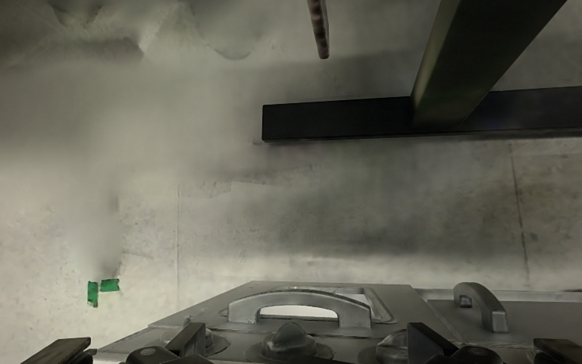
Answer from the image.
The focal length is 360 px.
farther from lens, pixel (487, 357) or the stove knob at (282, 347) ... stove knob at (282, 347)
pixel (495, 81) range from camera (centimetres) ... 41.5
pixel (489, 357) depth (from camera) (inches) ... 4.0
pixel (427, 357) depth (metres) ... 0.129
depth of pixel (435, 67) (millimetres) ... 382
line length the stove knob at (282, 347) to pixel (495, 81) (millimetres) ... 381
